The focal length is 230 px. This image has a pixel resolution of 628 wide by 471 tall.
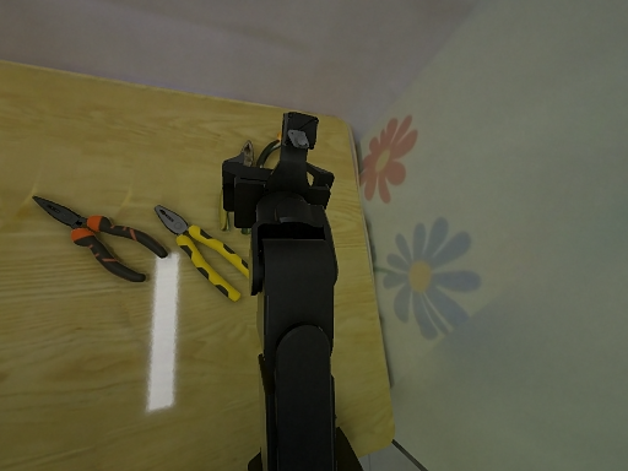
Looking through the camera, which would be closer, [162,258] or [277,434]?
[277,434]

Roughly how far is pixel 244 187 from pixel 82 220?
238 mm

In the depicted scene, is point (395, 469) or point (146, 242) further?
point (395, 469)

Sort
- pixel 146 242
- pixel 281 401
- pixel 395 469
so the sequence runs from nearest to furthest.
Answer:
1. pixel 281 401
2. pixel 146 242
3. pixel 395 469

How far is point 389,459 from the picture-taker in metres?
1.058

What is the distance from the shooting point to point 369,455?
1034 mm

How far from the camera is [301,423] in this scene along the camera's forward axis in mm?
167

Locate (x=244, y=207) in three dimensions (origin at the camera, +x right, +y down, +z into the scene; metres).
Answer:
(-0.074, -0.030, 0.242)

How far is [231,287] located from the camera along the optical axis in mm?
323

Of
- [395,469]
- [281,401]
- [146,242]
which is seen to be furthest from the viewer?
[395,469]

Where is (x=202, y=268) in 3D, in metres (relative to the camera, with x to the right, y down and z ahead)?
(-0.155, 0.045, 0.316)

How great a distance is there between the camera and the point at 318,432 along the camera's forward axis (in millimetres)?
171

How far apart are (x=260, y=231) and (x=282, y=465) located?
0.175 meters

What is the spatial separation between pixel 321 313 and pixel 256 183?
137 millimetres

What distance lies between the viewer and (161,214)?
1.044 ft

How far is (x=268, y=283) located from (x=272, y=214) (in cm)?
7.2

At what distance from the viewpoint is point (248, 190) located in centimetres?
22.6

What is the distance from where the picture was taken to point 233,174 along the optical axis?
226 millimetres

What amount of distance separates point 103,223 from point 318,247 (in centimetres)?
29.3

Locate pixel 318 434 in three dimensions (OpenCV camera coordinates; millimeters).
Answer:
(3, 151, 171)

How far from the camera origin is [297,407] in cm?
16.6

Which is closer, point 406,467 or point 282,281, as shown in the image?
point 282,281
